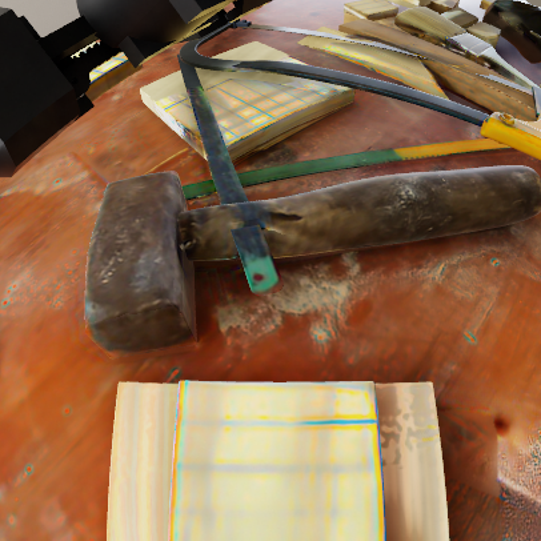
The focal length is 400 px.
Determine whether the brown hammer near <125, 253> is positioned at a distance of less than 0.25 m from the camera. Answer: Yep.
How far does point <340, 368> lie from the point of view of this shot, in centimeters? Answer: 18.2
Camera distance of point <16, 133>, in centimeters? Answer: 11.6
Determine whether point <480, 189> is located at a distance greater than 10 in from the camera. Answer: Nope.
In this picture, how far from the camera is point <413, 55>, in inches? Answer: 12.6
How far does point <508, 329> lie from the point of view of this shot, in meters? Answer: 0.191
